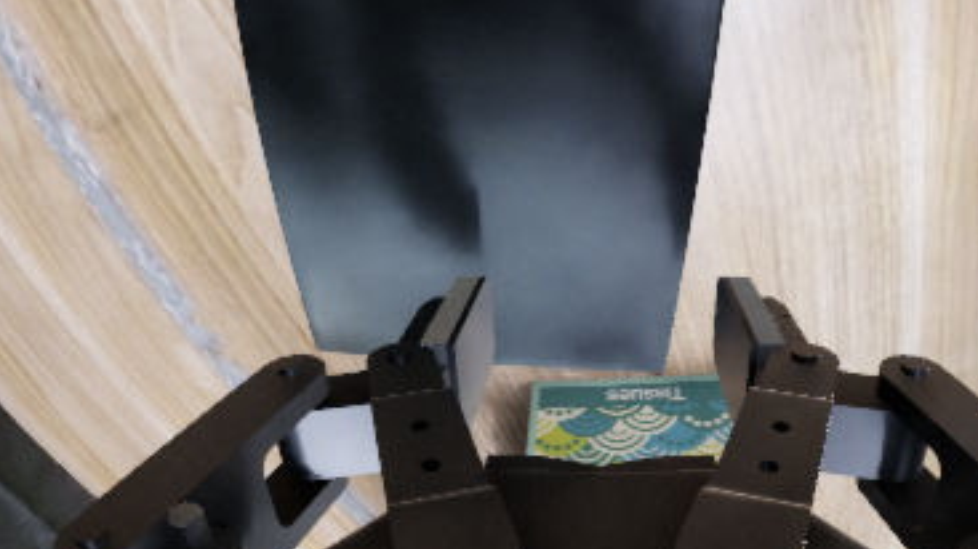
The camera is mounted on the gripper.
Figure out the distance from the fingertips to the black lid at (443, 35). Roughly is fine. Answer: Approximately 0.07m
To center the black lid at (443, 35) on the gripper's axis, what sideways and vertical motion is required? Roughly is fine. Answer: 0.04m to the left, then 0.06m up
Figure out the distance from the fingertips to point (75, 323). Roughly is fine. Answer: Approximately 0.35m
